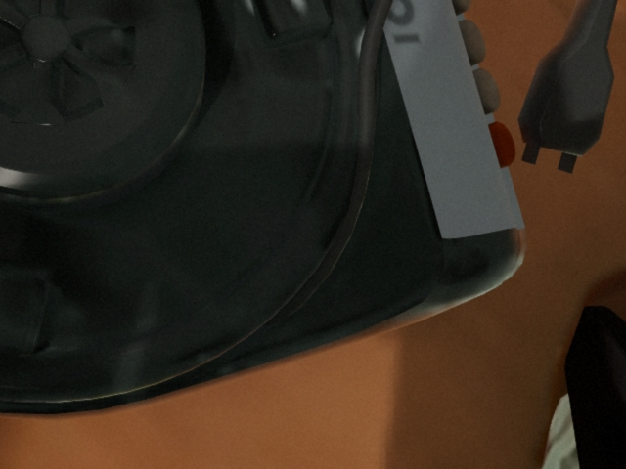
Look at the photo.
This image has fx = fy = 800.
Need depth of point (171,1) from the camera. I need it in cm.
14.6 cm
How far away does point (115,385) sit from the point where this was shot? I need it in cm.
15.1 cm
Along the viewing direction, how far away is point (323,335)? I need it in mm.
166 mm
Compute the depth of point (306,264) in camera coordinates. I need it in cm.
16.0 cm
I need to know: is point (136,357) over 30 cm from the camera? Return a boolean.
false
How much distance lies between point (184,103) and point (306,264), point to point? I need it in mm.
40 mm
